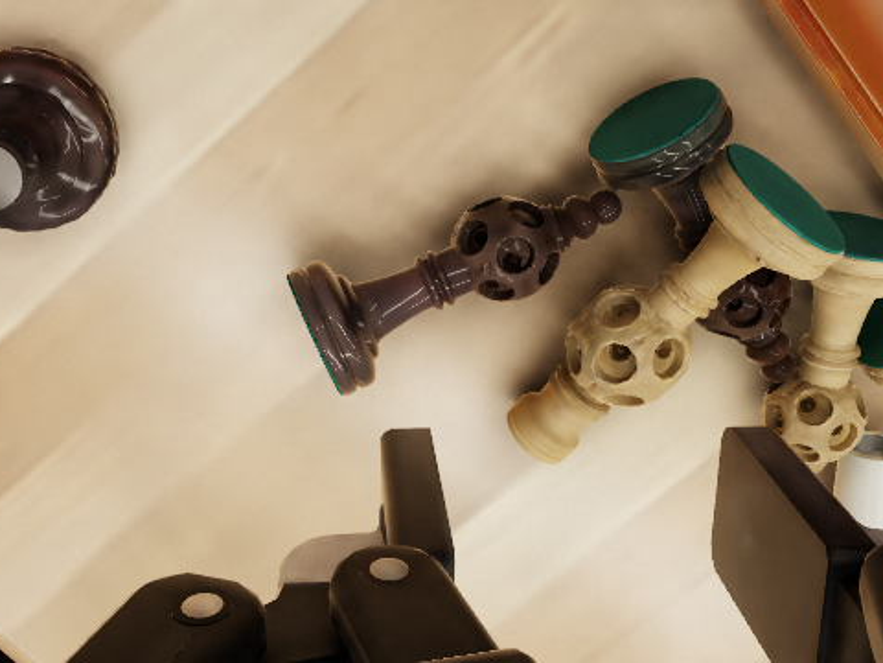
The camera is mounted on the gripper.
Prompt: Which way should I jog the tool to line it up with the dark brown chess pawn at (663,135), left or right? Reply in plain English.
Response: Confirmed: right.

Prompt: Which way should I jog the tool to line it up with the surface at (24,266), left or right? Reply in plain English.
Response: Confirmed: left.

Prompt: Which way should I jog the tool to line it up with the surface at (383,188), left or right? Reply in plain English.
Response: Confirmed: left.

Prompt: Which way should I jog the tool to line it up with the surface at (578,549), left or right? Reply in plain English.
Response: Confirmed: right.

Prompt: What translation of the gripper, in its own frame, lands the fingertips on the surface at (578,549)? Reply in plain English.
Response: It's 24 mm right, 67 mm down and 102 mm forward.

